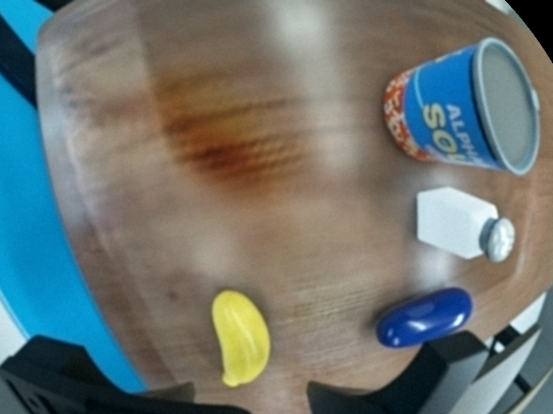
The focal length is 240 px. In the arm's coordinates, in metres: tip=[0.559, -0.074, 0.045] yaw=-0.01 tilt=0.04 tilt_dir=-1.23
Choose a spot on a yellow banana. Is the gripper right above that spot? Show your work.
Yellow banana: at (237, 333)
Spot straight below the gripper: (250, 370)
Offset right in the image ≈ -0.008 m
Offset up in the image ≈ 0.033 m
Image right, in the arm's axes = (cos(yaw), sin(yaw)) = (cos(-0.01), sin(-0.01)) = (1.000, -0.010)
Image up, in the arm's axes = (-sin(yaw), cos(yaw)) = (0.010, 1.000)
Move = offset right × image right + offset up × image up = -0.008 × (1.000, -0.010) + 0.033 × (0.010, 1.000) = (-0.008, 0.033) m
Goal = tip + move = (0.559, -0.074) + (-0.008, 0.033) = (0.551, -0.041) m
Distance to move = √((-0.008)² + 0.033²) = 0.034 m
Lined up (within 0.02 m)? 0.034 ≥ 0.02, so no
